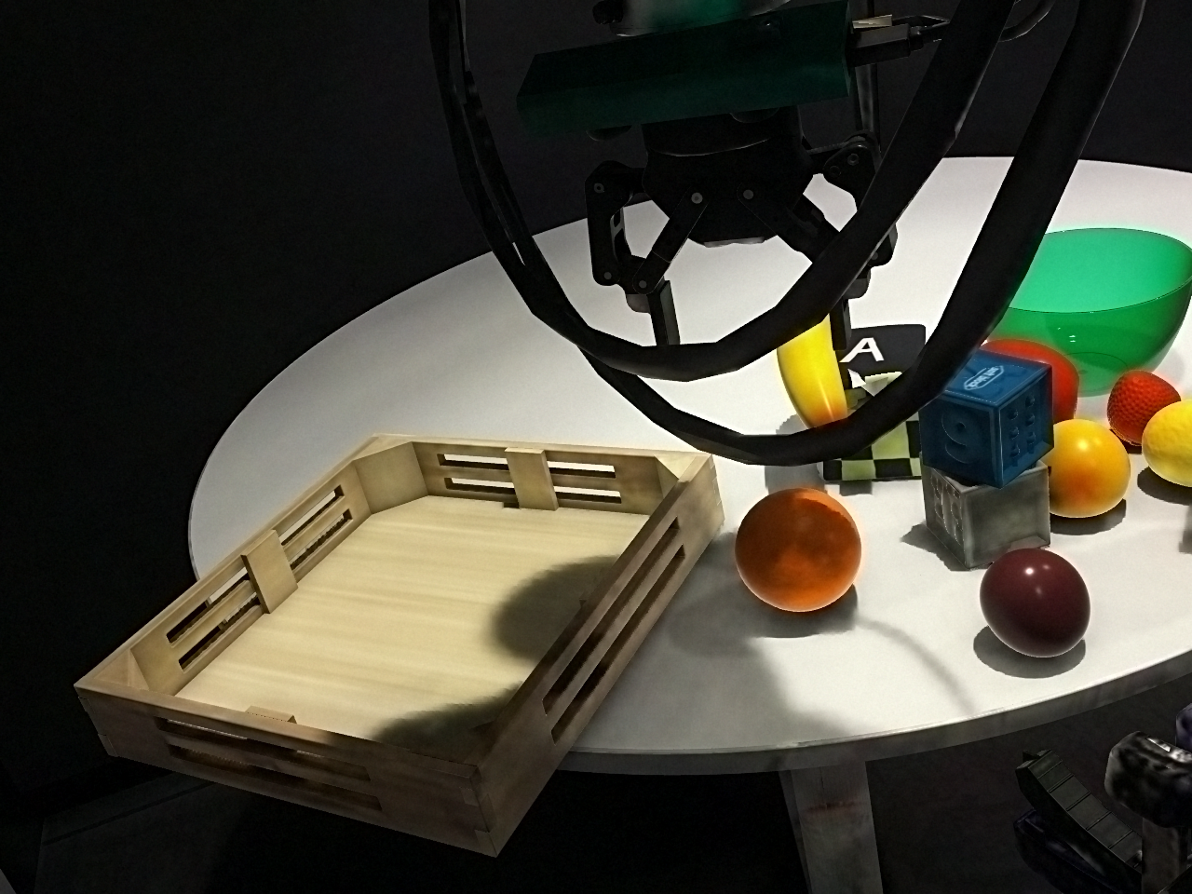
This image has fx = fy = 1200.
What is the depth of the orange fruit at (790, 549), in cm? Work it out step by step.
Actual size ≈ 7.1 cm
Endpoints: (734, 549), (861, 549)
Size in pixels = 861 - 734 = 127 px
Distance = focal length · actual size / size in pixels = 1200 · 7.1 / 127 = 67.1 cm
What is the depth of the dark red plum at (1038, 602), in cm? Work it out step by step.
Actual size ≈ 5.3 cm
Endpoints: (979, 602), (1090, 602)
Size in pixels = 1090 - 979 = 111 px
Distance = focal length · actual size / size in pixels = 1200 · 5.3 / 111 = 57.3 cm
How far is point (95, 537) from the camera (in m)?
1.652
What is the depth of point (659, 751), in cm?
62.0
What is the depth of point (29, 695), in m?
1.721
